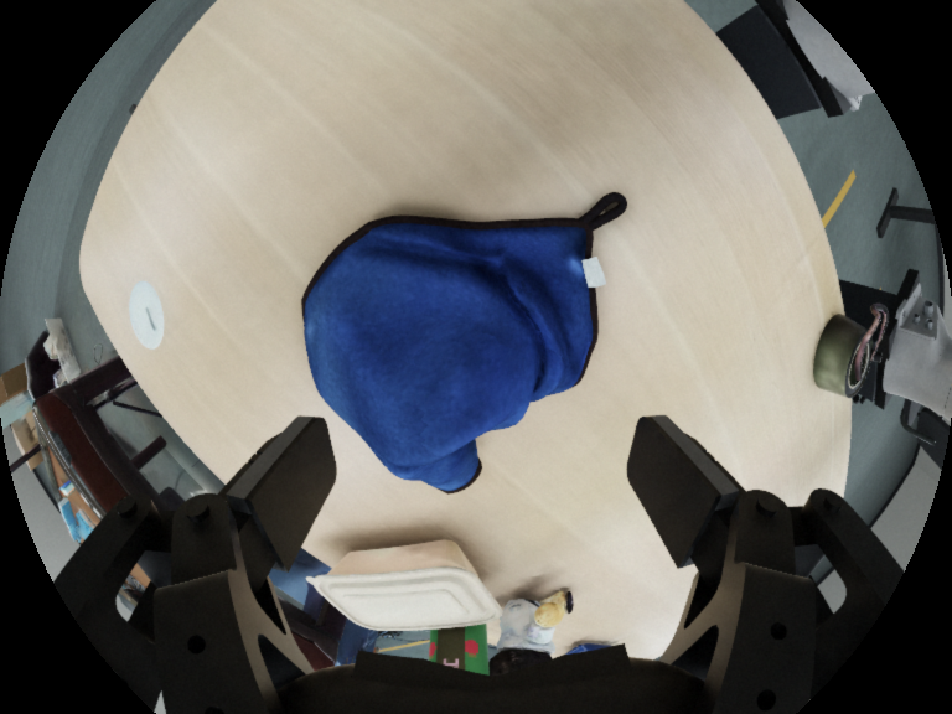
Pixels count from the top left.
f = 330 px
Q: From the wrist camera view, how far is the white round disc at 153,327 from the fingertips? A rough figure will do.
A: ~36 cm.
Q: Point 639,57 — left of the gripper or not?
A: No.
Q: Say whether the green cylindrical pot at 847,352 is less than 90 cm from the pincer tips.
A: Yes.
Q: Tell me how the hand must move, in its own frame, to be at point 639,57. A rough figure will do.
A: Right by 12 cm; up by 22 cm; forward by 14 cm.
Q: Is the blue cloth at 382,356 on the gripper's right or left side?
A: Left.
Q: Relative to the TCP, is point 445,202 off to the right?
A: No.
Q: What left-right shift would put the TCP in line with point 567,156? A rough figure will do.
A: Right by 6 cm.
